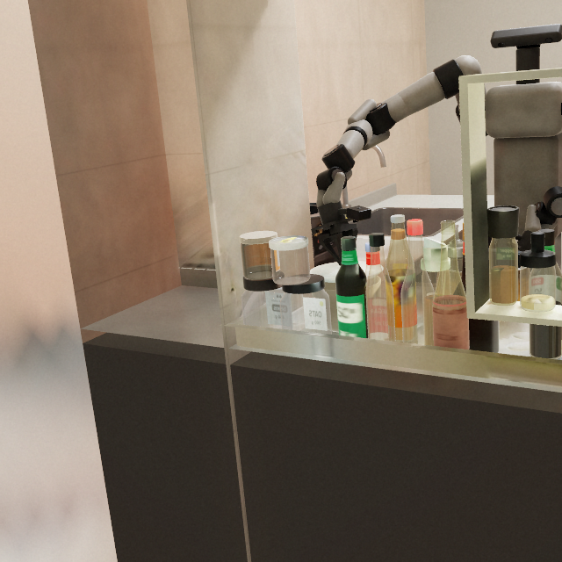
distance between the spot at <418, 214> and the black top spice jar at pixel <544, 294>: 1.93m.
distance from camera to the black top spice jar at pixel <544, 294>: 1.35m.
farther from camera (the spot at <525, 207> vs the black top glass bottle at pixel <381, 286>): The spot at <525, 207>.
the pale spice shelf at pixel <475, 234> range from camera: 1.38m.
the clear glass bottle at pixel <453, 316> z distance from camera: 1.45m.
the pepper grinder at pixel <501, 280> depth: 1.40m.
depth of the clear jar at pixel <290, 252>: 1.59m.
